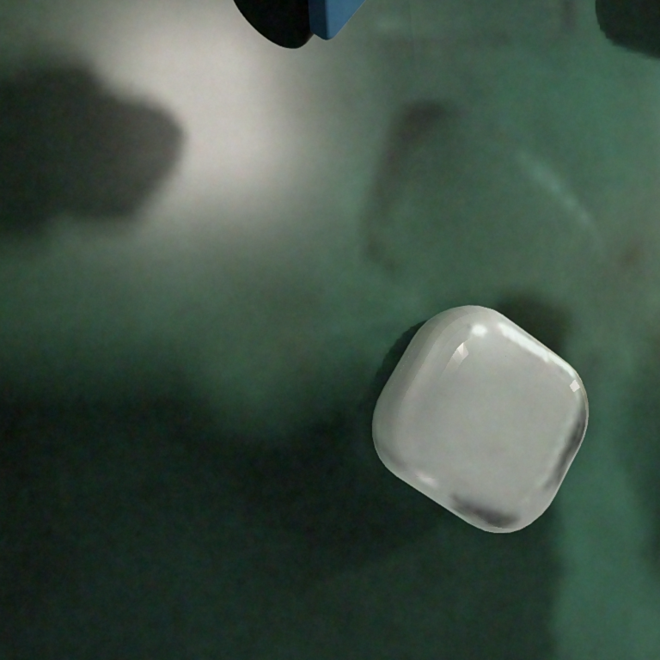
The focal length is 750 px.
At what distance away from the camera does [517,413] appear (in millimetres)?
185

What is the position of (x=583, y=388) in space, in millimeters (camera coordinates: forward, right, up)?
(196, 66, -15)

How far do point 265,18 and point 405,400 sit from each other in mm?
94

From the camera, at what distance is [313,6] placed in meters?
0.108

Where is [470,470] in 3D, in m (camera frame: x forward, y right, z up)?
(0.180, 0.034, -0.034)

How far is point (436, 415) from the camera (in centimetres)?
17.7

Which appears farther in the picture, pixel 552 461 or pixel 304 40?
pixel 552 461

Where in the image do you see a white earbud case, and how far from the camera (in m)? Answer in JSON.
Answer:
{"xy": [523, 431], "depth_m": 0.186}

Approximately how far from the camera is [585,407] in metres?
0.194

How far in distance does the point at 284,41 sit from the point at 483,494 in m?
0.115

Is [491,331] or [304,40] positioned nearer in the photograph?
[304,40]

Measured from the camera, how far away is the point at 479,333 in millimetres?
183

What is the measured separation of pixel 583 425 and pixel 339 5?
128 mm

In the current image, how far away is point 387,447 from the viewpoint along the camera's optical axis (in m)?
0.180

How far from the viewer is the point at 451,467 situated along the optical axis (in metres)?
0.178

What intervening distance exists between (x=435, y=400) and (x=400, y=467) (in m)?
0.018

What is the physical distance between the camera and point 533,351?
18.9 centimetres
